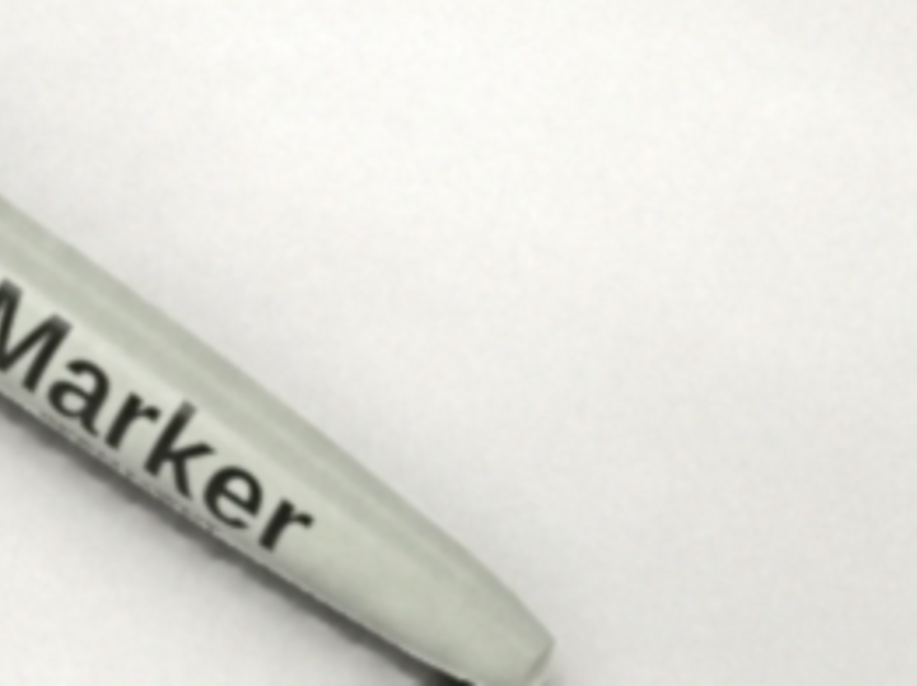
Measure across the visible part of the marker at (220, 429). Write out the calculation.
Actual span ≈ 1.5 cm
Edge pixels: (168, 503), (255, 381)
Span in pixels = √((255 - 168)² + (503 - 381)²) = 150 px
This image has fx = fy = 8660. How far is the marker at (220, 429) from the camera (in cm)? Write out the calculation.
Depth = focal length · actual span / span in pixels = 8660 · 1.5 / 150 = 86.6 cm
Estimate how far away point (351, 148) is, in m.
0.91
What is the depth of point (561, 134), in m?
0.92
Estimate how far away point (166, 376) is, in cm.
85.5
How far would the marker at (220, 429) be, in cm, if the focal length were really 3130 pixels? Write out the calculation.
Depth = focal length · actual span / span in pixels = 3130 · 1.5 / 150 = 31.3 cm
